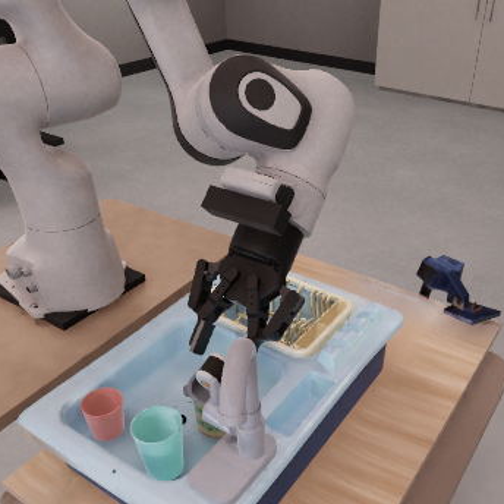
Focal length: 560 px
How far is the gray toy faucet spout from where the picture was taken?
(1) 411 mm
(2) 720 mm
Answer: 1
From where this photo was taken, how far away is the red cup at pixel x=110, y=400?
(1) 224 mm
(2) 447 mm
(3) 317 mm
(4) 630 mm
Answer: 4
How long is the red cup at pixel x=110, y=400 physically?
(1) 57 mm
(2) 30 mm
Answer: 1
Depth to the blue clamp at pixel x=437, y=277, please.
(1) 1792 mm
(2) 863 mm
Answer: 2
